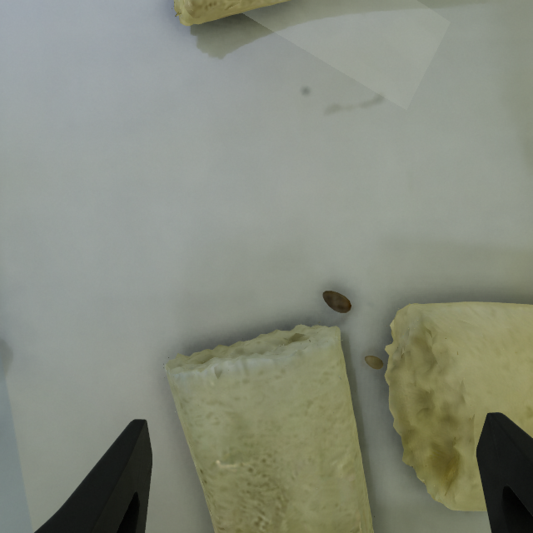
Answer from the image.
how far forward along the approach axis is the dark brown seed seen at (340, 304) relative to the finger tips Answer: Approx. 96 millimetres.
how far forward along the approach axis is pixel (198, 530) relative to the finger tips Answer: Approx. 55 millimetres.
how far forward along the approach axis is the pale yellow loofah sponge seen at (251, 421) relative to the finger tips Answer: Approx. 46 millimetres.
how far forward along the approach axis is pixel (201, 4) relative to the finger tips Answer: Approx. 123 millimetres.
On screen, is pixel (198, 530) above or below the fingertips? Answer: Below.
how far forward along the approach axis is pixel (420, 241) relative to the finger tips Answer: Approx. 112 millimetres.
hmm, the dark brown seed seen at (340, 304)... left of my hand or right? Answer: Right.
